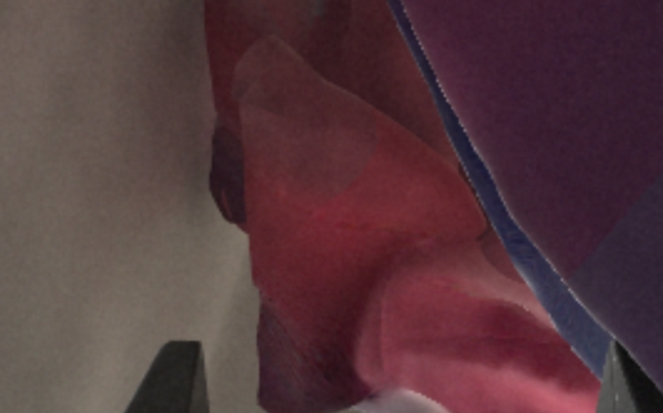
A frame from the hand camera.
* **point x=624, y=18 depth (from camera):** 11.2cm
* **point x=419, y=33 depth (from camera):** 13.3cm
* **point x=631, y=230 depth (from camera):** 10.5cm
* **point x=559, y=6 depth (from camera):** 11.8cm
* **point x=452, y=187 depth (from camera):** 22.5cm
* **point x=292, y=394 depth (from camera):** 24.3cm
